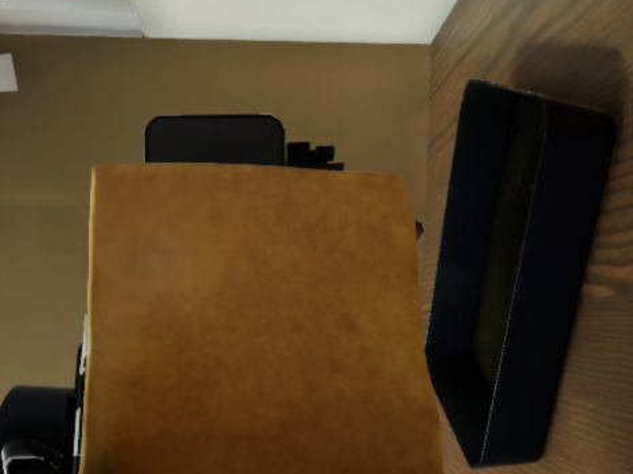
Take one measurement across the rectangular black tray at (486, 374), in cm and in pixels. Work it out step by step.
True span: about 27.4 cm
Opposite edges: (461, 449), (544, 95)
Apparent span = sqrt((544 - 461)^2 + (449 - 95)^2) = 364 px
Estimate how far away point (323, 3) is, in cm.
78.3
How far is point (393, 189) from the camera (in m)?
0.12
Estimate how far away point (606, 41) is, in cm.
42.2
